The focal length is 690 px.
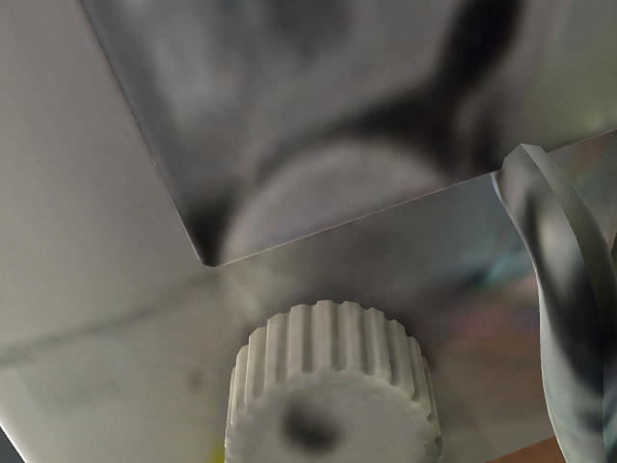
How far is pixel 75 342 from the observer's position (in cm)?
14.6

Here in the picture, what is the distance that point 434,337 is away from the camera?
145 mm

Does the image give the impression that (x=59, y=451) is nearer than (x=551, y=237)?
No

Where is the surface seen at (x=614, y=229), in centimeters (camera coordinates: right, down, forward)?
(6.0, 0.0, 13.6)

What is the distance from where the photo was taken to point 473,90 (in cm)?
11.3

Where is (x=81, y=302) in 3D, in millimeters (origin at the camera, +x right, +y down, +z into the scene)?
(-47, 15, 142)

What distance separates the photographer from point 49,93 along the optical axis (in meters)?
0.126

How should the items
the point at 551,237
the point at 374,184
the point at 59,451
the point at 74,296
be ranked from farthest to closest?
the point at 59,451, the point at 74,296, the point at 374,184, the point at 551,237

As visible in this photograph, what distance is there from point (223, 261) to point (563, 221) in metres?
0.059

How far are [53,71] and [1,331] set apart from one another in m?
0.059

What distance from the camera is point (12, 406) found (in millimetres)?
160

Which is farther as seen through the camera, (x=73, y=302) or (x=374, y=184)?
(x=73, y=302)

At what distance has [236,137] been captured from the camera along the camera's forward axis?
0.117 m

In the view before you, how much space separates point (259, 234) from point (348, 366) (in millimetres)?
28

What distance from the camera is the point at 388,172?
11.8 cm

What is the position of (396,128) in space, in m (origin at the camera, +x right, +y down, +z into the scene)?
(0.015, -0.017, 0.116)

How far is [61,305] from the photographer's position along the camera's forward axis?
143 millimetres

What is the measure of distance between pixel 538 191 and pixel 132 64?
2.65 inches

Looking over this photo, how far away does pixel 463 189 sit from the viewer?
0.435 feet

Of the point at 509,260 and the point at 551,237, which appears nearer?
the point at 551,237

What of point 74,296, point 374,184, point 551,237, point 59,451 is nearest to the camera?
point 551,237

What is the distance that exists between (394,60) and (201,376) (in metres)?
0.078

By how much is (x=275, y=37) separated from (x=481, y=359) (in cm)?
8.0
